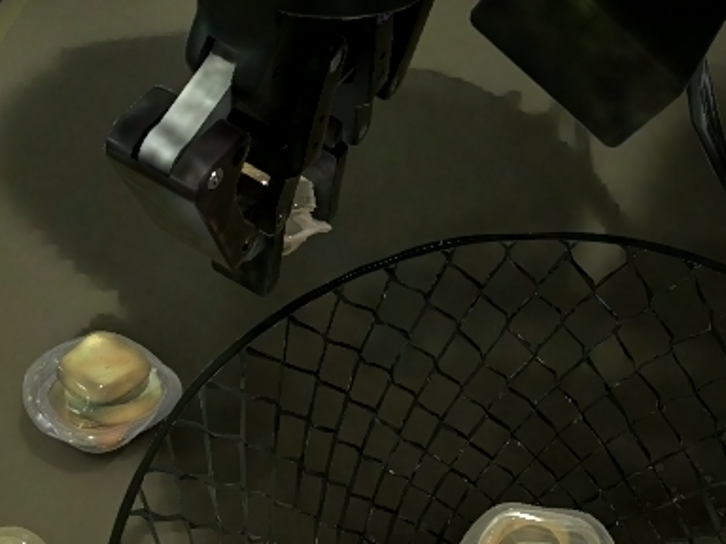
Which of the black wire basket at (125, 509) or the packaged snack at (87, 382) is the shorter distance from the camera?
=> black wire basket
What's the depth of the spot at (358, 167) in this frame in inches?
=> 17.5
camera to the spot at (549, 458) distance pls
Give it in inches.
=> 13.9
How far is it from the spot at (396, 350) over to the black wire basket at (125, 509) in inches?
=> 6.7
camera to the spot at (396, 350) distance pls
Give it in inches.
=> 15.0
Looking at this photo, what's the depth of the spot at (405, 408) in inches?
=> 14.4
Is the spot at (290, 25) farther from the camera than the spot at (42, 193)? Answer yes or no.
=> No.
